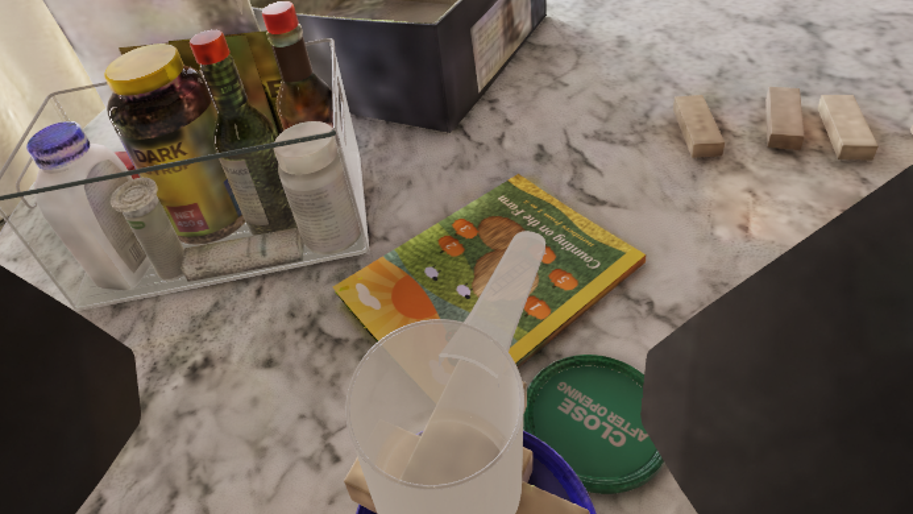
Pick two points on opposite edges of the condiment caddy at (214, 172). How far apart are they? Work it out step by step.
Real span ≈ 25.6 cm
Opposite edges: (1, 215), (356, 144)
Apparent span = sqrt((356 - 1)^2 + (215 - 144)^2) = 362 px
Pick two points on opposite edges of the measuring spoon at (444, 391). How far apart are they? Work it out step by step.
Real span ≈ 4.7 cm
Opposite edges: (350, 382), (524, 399)
Apparent span = sqrt((524 - 350)^2 + (399 - 382)^2) = 175 px
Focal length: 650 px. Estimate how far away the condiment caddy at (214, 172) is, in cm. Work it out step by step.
Distance = focal length * real span / apparent span = 650 * 25.6 / 362 = 46.0 cm
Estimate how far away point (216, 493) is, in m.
0.391
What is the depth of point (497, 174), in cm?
58.1
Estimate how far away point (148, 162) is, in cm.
50.0
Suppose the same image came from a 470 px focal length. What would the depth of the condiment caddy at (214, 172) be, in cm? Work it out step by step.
Distance = focal length * real span / apparent span = 470 * 25.6 / 362 = 33.2 cm
